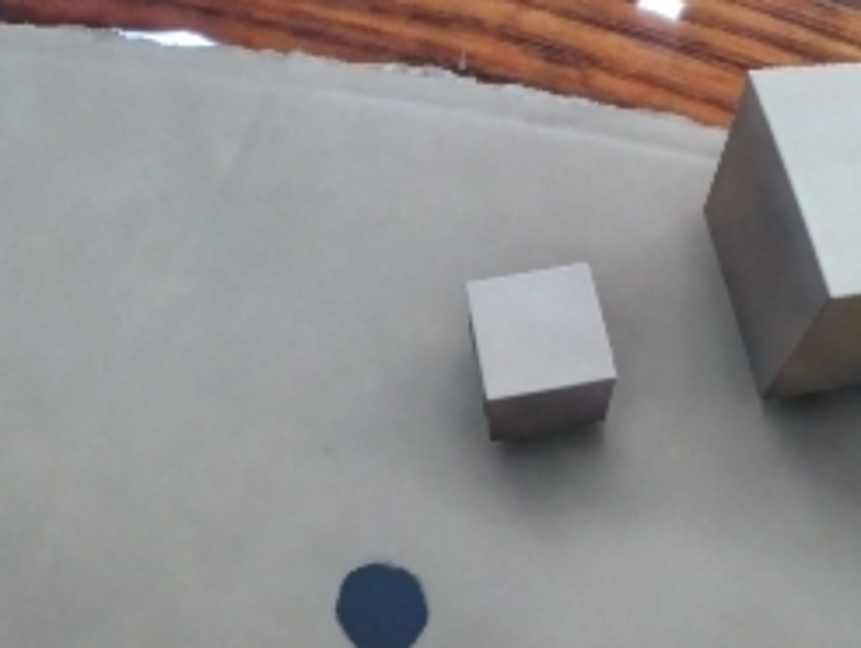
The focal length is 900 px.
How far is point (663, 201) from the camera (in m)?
0.247
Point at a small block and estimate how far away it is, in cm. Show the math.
Position in the image: (540, 316)
Opposite edges: (528, 273), (556, 430)
Span in the image = √((556 - 528)² + (430 - 273)²) = 159 px
Physical span ≈ 3.8 cm
Depth = focal length × physical span / span in the image = 900 × 3.8 / 159 = 21.5 cm
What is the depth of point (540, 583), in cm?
20.3
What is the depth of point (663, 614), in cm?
19.9
